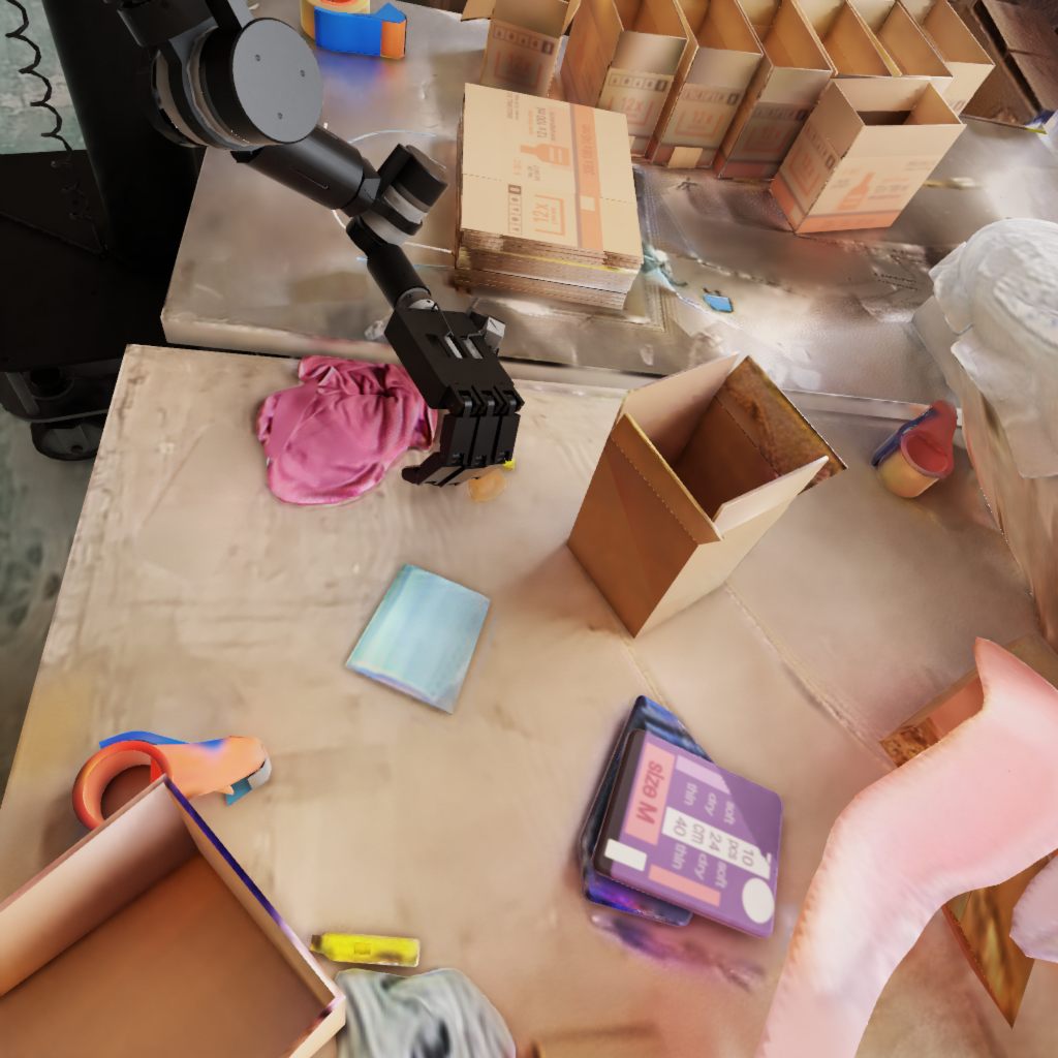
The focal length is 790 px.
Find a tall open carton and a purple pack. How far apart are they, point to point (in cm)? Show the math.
Tall open carton: at (677, 511), depth: about 77.1 cm
Purple pack: at (677, 815), depth: about 84.7 cm
Gap across the image: about 32.4 cm
Depth gap = 84.7 - 77.1 = 7.6 cm
Straight-line distance = sqrt(gap across the image^2 + depth gap^2) = sqrt(32.4^2 + 7.6^2) = 33.3 cm
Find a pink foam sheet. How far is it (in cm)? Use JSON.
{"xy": [879, 874], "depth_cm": 65.2}
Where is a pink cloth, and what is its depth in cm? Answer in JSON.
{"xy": [364, 419], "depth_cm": 100.3}
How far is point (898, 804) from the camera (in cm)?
69.5
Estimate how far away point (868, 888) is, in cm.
64.5
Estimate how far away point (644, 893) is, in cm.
81.8
